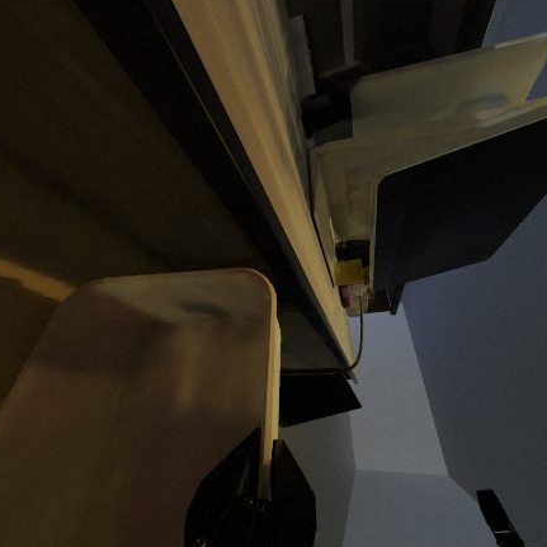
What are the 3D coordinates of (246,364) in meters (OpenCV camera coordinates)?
(-0.020, 0.077, 0.187)

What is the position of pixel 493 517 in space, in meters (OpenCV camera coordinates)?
(0.394, 0.435, 0.352)

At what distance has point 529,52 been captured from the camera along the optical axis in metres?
0.287

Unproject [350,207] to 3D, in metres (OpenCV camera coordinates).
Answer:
(0.177, -0.147, 0.476)

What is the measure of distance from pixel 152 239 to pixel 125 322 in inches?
3.86

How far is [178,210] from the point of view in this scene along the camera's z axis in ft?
0.712

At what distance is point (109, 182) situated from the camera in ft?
0.642

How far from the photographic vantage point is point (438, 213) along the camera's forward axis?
324 millimetres

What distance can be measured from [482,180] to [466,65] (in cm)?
20.3

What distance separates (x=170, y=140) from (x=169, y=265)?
0.184 meters

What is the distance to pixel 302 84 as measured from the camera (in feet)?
1.507

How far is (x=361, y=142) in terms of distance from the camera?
0.358m

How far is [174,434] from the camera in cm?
17.5

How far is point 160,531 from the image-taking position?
148mm

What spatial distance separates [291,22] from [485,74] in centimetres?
34.2

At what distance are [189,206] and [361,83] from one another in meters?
0.402

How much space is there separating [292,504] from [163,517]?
0.140 m

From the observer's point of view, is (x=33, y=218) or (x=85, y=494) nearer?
(x=85, y=494)

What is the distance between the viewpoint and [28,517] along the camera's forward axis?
0.460 ft

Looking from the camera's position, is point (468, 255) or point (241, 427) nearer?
point (241, 427)

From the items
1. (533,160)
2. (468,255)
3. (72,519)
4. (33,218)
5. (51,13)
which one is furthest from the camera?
(468,255)

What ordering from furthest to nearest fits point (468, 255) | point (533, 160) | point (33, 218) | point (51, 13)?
1. point (468, 255)
2. point (533, 160)
3. point (33, 218)
4. point (51, 13)

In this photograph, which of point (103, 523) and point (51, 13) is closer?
point (51, 13)
